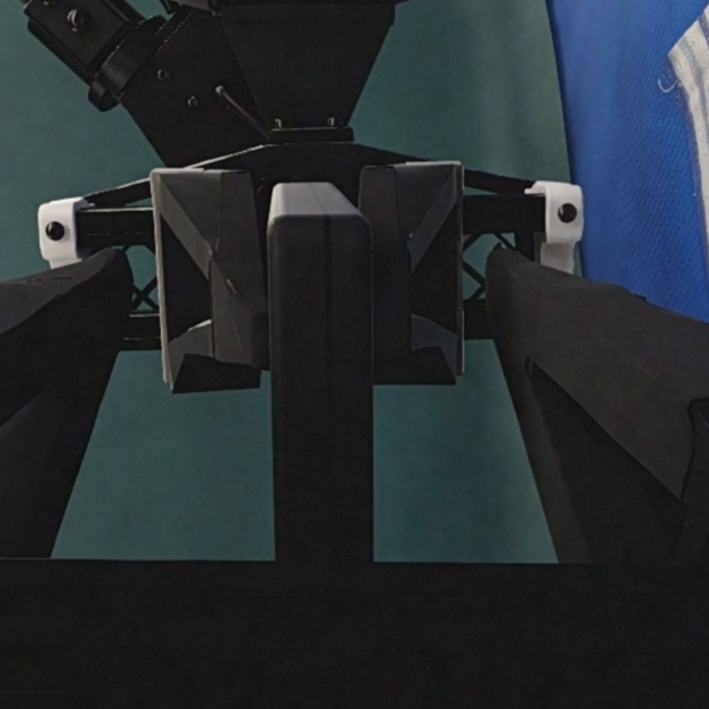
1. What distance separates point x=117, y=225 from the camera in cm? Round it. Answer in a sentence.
The depth is 28 cm.
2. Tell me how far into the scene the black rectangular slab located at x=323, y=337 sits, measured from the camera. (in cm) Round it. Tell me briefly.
About 14 cm from the camera.
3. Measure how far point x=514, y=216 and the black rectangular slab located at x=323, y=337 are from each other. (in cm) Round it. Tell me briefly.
Roughly 16 cm.
